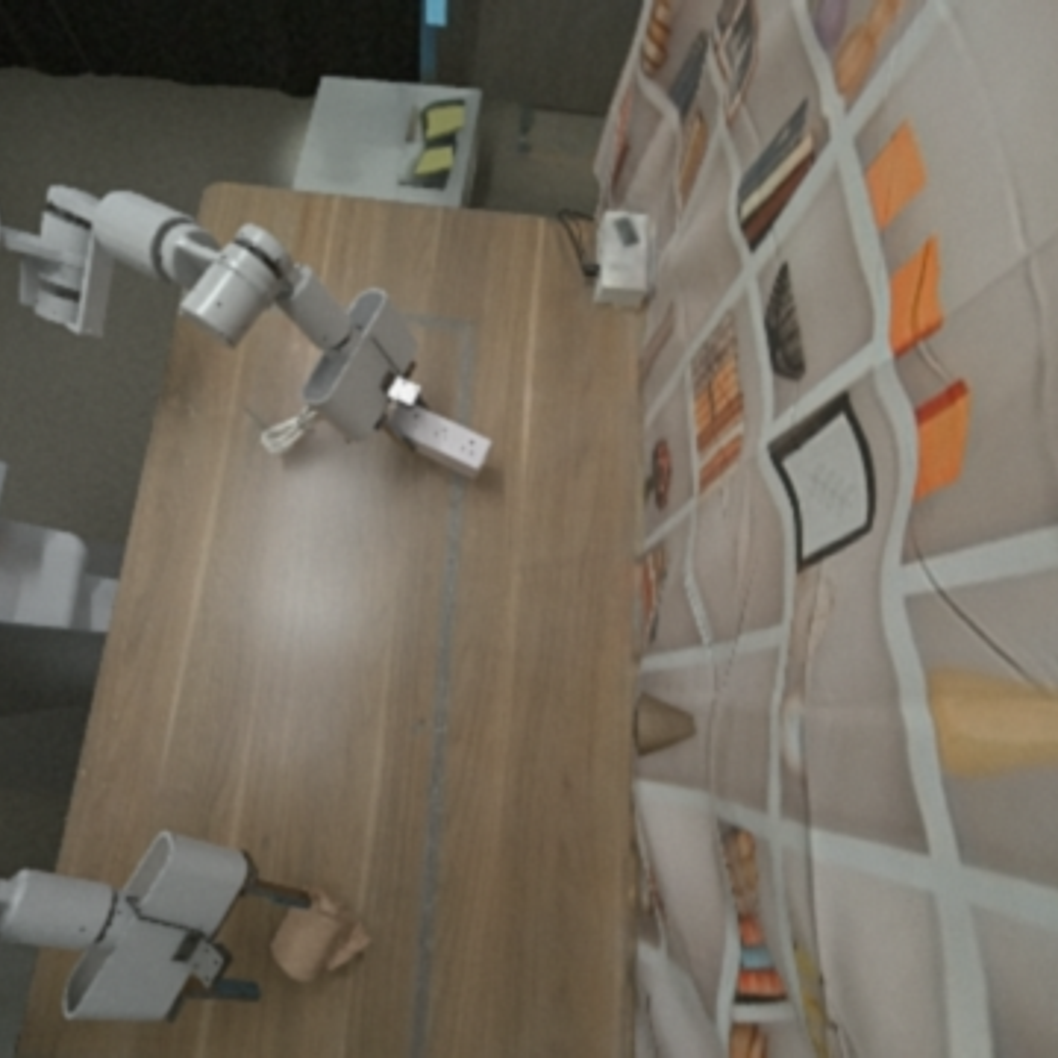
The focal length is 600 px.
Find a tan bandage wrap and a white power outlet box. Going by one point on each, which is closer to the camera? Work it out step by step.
Tan bandage wrap: pixel (318, 947), depth ≈ 70.3 cm
White power outlet box: pixel (633, 248), depth ≈ 94.0 cm
Compare the depths: 70.3 < 94.0
Closer to the camera: tan bandage wrap
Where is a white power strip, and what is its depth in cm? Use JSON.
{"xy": [436, 445], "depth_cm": 81.4}
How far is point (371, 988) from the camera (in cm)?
74.7
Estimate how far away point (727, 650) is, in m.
0.61
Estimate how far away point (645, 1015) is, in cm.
72.1
